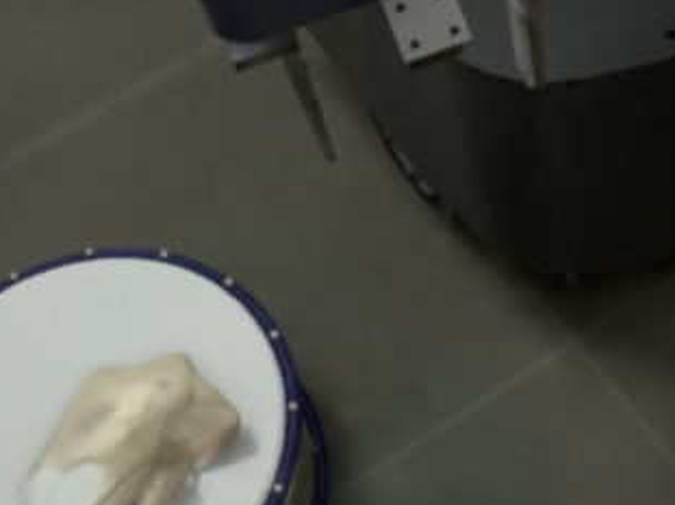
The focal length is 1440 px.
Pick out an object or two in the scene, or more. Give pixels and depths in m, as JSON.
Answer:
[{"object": "cream cloth", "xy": [105, 443], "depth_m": 1.266}]

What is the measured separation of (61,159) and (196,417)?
21.85 inches

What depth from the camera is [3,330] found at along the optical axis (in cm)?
139.0

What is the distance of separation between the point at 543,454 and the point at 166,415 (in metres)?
0.369

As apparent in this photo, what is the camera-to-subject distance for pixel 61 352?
1.363m

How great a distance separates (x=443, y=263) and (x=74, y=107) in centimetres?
52.0

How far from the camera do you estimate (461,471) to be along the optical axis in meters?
1.385

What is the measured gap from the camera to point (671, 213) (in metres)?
1.268

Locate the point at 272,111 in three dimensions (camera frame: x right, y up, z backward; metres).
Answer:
(-0.076, 0.165, -1.677)

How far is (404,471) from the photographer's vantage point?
1.397m

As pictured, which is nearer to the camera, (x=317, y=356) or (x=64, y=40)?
(x=317, y=356)

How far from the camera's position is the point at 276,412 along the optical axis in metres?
1.283

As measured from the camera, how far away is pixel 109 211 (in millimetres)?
1642

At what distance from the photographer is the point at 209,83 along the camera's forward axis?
1.720m

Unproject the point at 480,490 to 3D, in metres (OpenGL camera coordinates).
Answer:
(0.136, -0.226, -1.371)

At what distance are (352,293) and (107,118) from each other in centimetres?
41.0
